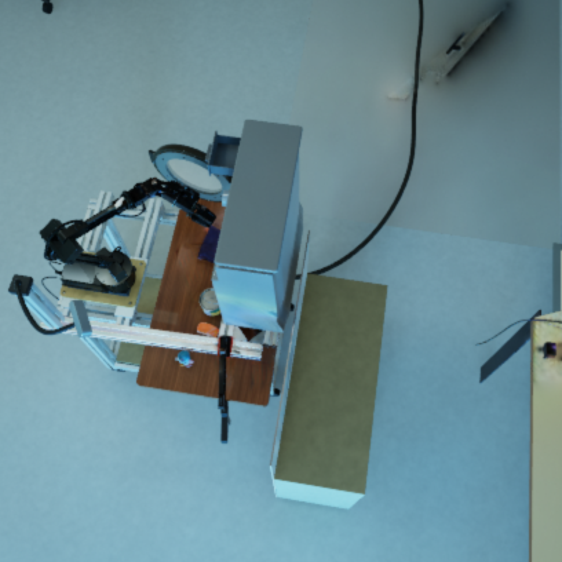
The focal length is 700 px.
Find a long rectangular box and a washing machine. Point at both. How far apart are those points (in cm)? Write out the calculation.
Long rectangular box: at (335, 442), depth ≈ 199.1 cm
Washing machine: at (250, 291), depth ≈ 165.0 cm
Difference in the image plane ≈ 50.8 cm
Depth difference = 199.1 - 165.0 = 34.1 cm
Distance = √(difference in the image plane² + depth difference²) = √(50.8² + 34.1²) = 61.2 cm
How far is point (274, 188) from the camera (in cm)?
161.1
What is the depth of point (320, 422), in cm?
201.5
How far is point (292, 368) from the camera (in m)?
2.081
